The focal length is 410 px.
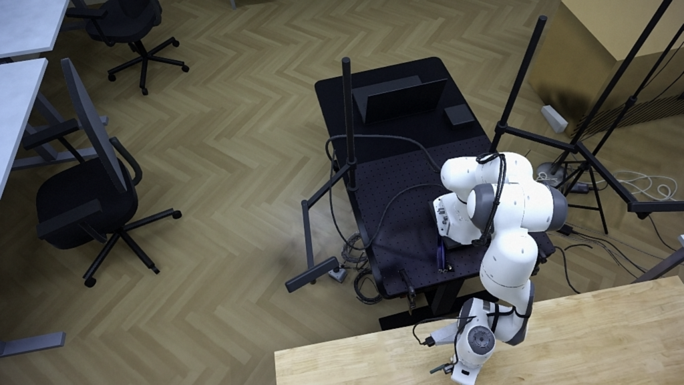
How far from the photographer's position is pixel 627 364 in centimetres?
136.9

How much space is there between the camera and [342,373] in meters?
1.398

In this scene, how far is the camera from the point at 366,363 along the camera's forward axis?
1.412m

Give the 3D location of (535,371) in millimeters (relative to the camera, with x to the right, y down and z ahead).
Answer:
(641, 594, 1371)

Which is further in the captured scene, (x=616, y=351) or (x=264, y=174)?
(x=264, y=174)

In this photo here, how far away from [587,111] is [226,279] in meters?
2.390

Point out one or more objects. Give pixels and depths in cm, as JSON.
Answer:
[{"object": "light stand", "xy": [584, 165], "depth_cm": 214.2}, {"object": "laptop computer", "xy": [417, 93], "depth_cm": 178.7}, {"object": "white rectangular block", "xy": [560, 125], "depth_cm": 273.2}, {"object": "small box computer", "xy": [459, 121], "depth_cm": 186.9}]

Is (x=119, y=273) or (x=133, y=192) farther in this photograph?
(x=119, y=273)

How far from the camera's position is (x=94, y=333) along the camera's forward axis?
2211mm

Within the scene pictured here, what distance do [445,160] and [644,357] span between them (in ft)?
3.211

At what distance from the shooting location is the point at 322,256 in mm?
2386

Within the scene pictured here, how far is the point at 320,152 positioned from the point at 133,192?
1.186m

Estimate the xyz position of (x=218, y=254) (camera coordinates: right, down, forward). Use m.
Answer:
(-0.728, 0.363, 2.429)

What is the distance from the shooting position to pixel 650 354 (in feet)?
4.534

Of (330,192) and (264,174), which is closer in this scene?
(330,192)

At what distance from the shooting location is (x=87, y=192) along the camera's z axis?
2132mm

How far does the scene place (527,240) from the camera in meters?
0.920

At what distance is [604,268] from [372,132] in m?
1.499
